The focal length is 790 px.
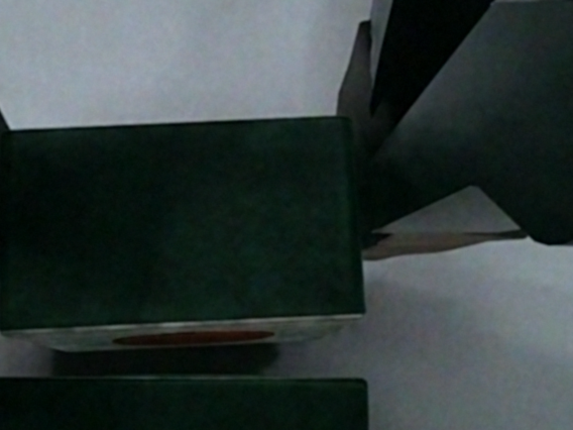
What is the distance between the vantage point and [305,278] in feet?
0.25

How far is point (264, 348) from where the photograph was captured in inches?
4.81

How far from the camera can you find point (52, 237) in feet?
0.25

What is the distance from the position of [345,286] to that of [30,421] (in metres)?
0.03

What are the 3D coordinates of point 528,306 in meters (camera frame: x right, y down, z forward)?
(0.038, 0.014, 0.128)

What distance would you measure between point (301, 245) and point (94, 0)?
3.01 inches

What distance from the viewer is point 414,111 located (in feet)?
0.21

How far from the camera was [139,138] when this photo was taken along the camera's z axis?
0.259 ft

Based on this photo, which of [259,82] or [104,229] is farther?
[259,82]

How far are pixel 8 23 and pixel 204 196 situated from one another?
72 millimetres

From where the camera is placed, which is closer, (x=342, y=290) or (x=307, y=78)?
(x=342, y=290)

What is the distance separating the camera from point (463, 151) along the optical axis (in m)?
0.05

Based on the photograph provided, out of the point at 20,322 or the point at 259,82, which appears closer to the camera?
the point at 20,322

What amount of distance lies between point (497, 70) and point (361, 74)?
0.04 meters

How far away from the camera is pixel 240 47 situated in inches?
5.29

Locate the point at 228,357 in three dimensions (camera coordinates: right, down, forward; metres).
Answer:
(-0.009, 0.022, 0.121)

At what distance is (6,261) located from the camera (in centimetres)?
7.5

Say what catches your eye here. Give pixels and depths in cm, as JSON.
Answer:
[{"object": "sushi slice", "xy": [124, 262], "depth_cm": 7.6}]
